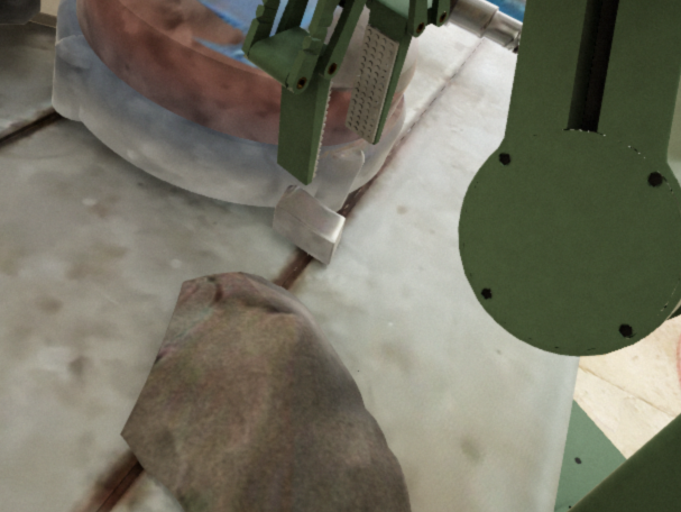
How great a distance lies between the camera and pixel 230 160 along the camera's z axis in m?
0.401

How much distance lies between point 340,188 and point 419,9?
143 mm

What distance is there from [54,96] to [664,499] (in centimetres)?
69.2

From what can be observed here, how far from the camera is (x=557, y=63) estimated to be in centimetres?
18.4

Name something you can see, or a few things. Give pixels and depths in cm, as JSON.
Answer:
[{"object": "dark brown rag", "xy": [267, 399], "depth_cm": 31.3}, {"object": "small metal block", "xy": [311, 226], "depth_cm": 40.4}]

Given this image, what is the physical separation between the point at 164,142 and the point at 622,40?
289 mm

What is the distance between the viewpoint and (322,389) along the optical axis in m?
0.331

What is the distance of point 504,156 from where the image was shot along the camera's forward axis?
0.198 m

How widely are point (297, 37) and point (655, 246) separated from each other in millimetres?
189

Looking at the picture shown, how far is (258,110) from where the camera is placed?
15.25 inches

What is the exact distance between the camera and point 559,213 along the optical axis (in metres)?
0.190

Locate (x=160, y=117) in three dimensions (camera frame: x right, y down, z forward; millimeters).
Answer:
(-107, -83, 393)

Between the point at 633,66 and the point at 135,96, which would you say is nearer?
the point at 633,66

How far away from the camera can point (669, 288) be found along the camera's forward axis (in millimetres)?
175

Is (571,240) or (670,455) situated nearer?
(571,240)

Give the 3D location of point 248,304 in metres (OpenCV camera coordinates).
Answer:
(-0.049, 0.026, 0.355)

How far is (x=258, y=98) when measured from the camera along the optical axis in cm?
38.1

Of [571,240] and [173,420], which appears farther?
[173,420]
